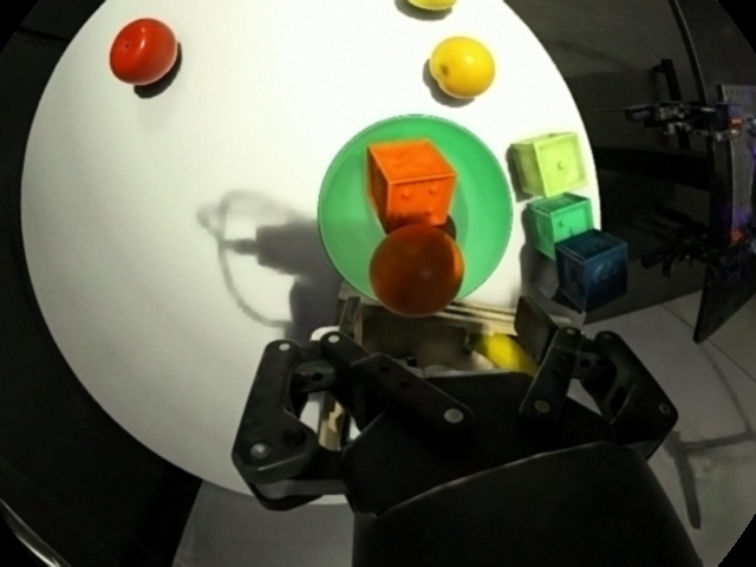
1. Tell me the sideways offset of the orange block relative to the end effector. Measure in m.
left by 0.002 m
2. How far sideways must you move the gripper to be aligned with the red fruit at pixel (157, 52), in m?
left by 0.250 m
3. gripper has to go right for the light green cube at pixel (548, 152)?
yes
4. How much higher or lower than the tool line is the red fruit at pixel (157, 52), as seen by the wrist camera, in m?
up by 0.211 m
5. Distance, please: fingertips to the green cube at pixel (547, 220). Measure in m.
0.181 m
6. What's the z-distance of the red fruit at pixel (157, 52) from the camera, in m?
0.179 m
7. The orange ball — how far ahead of the fingertips along the approach axis, in m?
0.032 m
